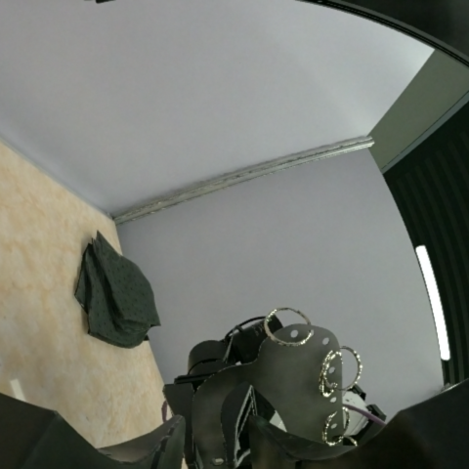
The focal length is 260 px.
Estimate the distance from the camera to the grey metal plate at (294, 374). No need to be exact.

11 centimeters.

In the end effector frame, what up/down move lines me up with the point at (85, 408)? No need to be exact.

Around 19 centimeters down, I think.

Q: in the end effector's frame, how should the end effector translate to align with the grey metal plate at (294, 374)? No need to be exact.

I'd say 4 centimeters to the right and 1 centimeter up.

In end-effector terms, how much left/right and up/down until the tool tip points at the point at (131, 24)? No need to be exact.

About 10 centimeters to the left and 31 centimeters up.

